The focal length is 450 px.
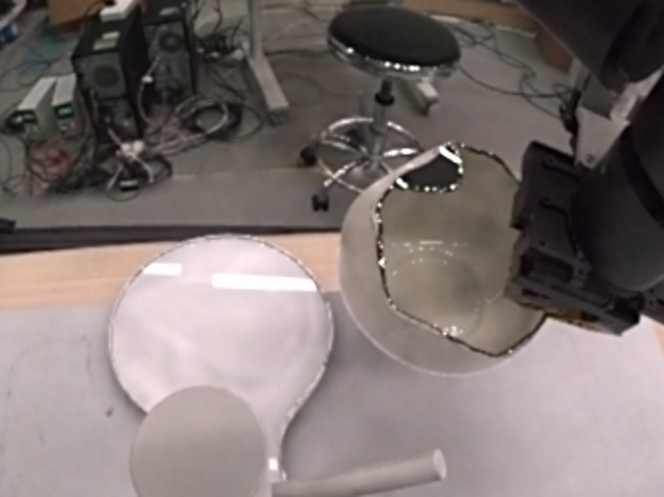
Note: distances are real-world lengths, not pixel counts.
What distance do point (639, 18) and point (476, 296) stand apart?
221 mm

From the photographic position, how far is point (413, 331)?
216 millimetres

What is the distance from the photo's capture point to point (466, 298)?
0.305m

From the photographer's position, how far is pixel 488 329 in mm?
284

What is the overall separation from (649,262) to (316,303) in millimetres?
244

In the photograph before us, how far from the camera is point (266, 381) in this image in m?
0.304

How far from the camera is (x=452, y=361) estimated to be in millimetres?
223

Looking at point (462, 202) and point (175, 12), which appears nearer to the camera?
point (462, 202)

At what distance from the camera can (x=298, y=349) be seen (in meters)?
0.321

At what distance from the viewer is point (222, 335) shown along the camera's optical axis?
32.0cm

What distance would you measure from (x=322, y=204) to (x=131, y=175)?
0.579 metres

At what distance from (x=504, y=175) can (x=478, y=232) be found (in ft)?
0.174

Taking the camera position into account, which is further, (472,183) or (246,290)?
(246,290)

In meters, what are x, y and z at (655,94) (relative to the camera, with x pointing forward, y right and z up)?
(0.121, 0.110, 0.054)

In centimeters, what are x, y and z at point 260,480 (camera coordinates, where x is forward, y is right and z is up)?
(4.9, -0.8, -2.8)

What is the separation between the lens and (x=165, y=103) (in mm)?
1523

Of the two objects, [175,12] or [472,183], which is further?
[175,12]
